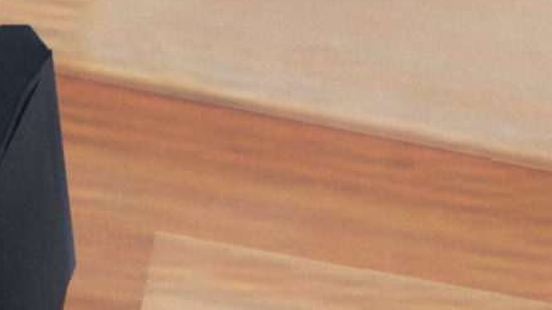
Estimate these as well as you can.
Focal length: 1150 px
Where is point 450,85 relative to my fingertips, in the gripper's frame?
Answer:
0.9 in to the right, 2.0 in down, 4.1 in forward.
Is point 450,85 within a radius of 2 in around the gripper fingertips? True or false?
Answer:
False.
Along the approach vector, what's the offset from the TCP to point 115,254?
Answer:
3.8 in.
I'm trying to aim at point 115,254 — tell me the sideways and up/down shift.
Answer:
1.7 in to the left, 3.4 in down.
